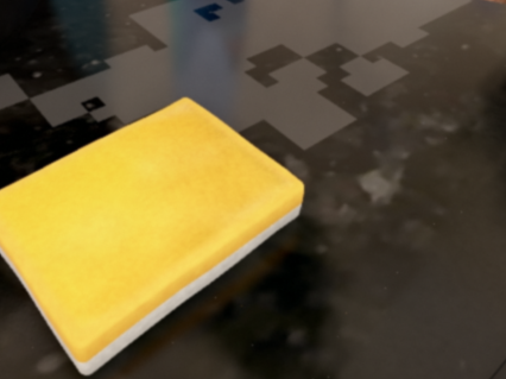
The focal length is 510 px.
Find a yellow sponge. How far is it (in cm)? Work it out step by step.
Pixel: (152, 203)
Endpoints: (27, 292), (248, 142)
Span in pixels = √((248 - 27)² + (292 - 142)²) = 267 px
Physical span ≈ 10.4 cm
Distance from the camera = focal length · physical span / span in pixels = 510 · 10.4 / 267 = 19.9 cm
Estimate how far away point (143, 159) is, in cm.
21.3
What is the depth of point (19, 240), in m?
0.18
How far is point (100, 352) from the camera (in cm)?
16.1
